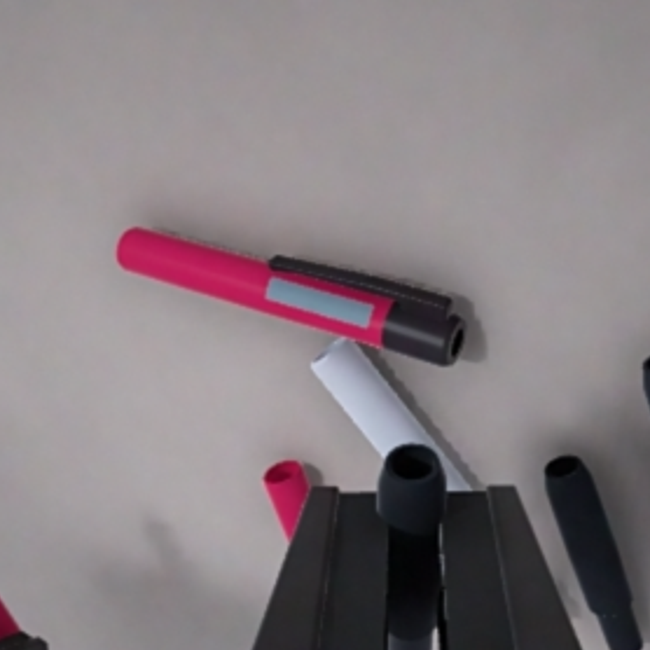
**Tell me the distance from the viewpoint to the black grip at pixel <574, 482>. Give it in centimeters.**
Roughly 16.0 cm.

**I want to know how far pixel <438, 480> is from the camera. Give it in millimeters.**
Roughly 115 mm.

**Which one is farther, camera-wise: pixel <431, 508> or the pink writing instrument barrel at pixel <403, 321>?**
The pink writing instrument barrel at pixel <403, 321>.

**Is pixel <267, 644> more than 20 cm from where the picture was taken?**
No.

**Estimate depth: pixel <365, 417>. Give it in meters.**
Roughly 0.178 m.

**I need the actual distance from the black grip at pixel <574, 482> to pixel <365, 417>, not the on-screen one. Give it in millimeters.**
Roughly 46 mm.

